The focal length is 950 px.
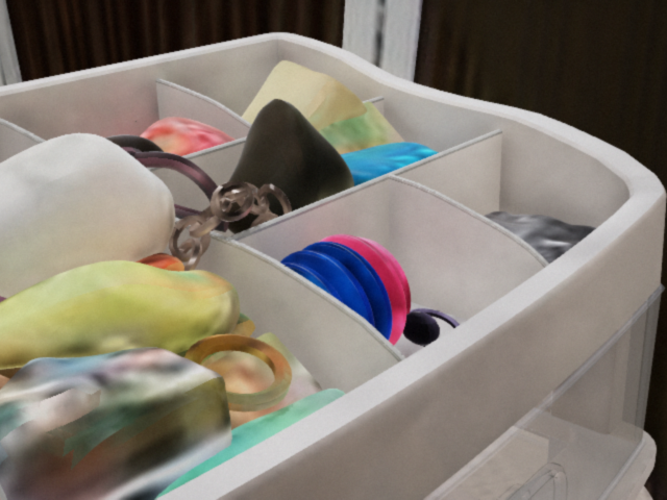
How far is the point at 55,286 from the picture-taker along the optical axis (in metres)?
0.177

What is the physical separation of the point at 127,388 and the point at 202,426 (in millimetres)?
14

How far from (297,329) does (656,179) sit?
12.4 centimetres

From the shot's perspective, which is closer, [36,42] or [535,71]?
[535,71]

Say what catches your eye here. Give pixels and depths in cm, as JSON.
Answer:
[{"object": "chain", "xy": [241, 189], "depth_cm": 20.9}]

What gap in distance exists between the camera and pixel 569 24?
0.840m

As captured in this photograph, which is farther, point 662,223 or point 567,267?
point 662,223

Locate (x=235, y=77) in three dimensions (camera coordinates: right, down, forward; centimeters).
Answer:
(-3.4, -5.9, 32.3)

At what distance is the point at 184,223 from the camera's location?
8.18 inches

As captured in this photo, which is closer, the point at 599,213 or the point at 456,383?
the point at 456,383

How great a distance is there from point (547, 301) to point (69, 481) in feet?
0.363

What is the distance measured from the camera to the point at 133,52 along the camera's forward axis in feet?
3.372

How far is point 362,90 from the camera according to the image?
0.317 m

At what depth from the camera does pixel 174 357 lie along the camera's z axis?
159 mm

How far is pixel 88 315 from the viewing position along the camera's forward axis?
0.174 m

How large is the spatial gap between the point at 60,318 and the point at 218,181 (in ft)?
0.314

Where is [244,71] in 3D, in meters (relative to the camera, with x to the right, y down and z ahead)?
(-0.031, -0.062, 0.325)

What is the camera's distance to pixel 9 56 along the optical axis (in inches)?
43.98
